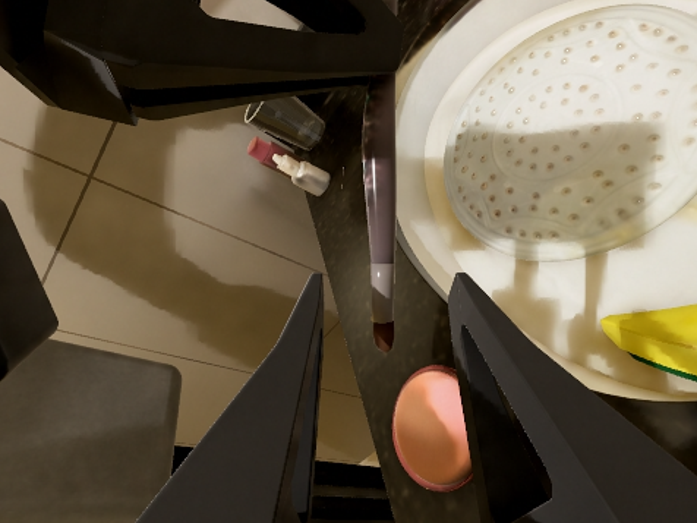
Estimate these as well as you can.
- I'd like the distance from the camera to the makeup brush @ (384, 268). [inches] Roughly is fine. Digits only.
= 5
- What's the depth of the clear drinking glass @ (268, 115) in this frame? [inches] Roughly is fine. Digits only.
= 19
- How much greater is the camera distance to the point at (583, 128) than to the point at (315, 399)? [inches] Roughly is fine. Digits only.
= 6
- Distance between the point at (560, 478) and the makeup brush @ (384, 268) please
[inches] Roughly is fine. Digits only.
= 3
- Depth estimate for the point at (306, 270), please. [inches] Roughly is fine. Digits only.
= 31
